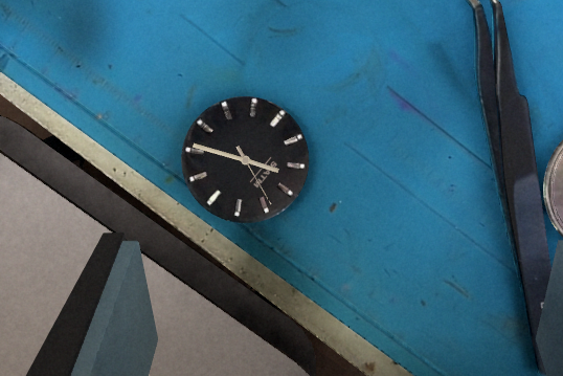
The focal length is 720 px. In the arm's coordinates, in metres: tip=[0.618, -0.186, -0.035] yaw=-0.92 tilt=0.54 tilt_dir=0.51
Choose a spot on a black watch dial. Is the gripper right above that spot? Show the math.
Black watch dial: pixel (246, 172)
Going straight down, the gripper lands at: (329, 254)
Offset right in the image ≈ -0.022 m
Offset up in the image ≈ 0.023 m
Image right, in the arm's axes = (cos(yaw), sin(yaw)) = (cos(-0.92), sin(-0.92)) = (0.606, -0.796)
Image up, in the arm's axes = (-sin(yaw), cos(yaw)) = (0.796, 0.606)
Move = offset right * image right + offset up * image up = -0.022 * (0.606, -0.796) + 0.023 * (0.796, 0.606) = (0.005, 0.031) m
New position = tip + move = (0.618, -0.186) + (0.005, 0.031) = (0.623, -0.155) m
Length of the move = sqrt(0.005^2 + 0.031^2) = 0.031 m
Lined up (within 0.02 m)? 0.031 >= 0.02, so no
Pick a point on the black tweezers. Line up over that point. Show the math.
Black tweezers: pixel (497, 80)
Going straight down, the gripper lands at: (329, 254)
Offset right in the image ≈ 0.044 m
Offset up in the image ≈ 0.047 m
Image right, in the arm's axes = (cos(yaw), sin(yaw)) = (cos(-0.92), sin(-0.92)) = (0.606, -0.796)
Image up, in the arm's axes = (-sin(yaw), cos(yaw)) = (0.796, 0.606)
Move = offset right * image right + offset up * image up = 0.044 * (0.606, -0.796) + 0.047 * (0.796, 0.606) = (0.064, -0.007) m
New position = tip + move = (0.618, -0.186) + (0.064, -0.007) = (0.682, -0.193) m
Length of the move = sqrt(0.064^2 + (-0.007)^2) = 0.064 m
Lined up to begin with (within 0.02 m)? 0.064 >= 0.02, so no
